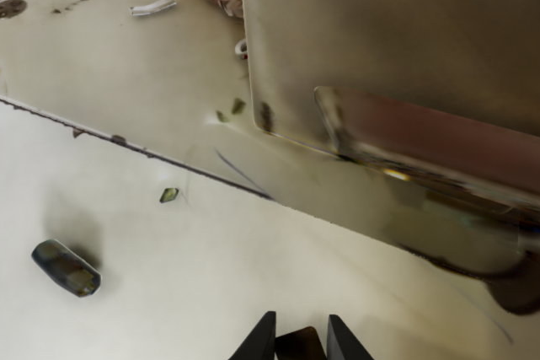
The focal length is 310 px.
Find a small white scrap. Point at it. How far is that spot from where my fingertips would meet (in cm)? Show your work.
Where the fingertips would meet: pixel (301, 327), depth ~ 10.6 cm
Small white scrap: pixel (140, 9), depth ~ 22.7 cm
Ahead = object depth - fingertip depth = 22.7 - 10.6 = 12.1 cm
Right of the fingertips ~ -11.2 cm
Down from the fingertips ~ -17.3 cm
Distance = sqrt(ahead**2 + right**2 + down**2) = sqrt(12.1**2 + (-11.2)**2 + (-17.3)**2) = 23.9 cm
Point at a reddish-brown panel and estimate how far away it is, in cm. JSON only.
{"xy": [392, 127], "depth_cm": 9.7}
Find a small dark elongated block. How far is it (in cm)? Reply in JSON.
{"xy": [55, 260], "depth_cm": 12.7}
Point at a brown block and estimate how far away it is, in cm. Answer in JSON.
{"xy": [301, 345], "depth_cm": 10.2}
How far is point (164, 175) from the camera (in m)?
0.161
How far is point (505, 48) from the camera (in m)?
0.091
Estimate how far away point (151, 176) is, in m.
0.161
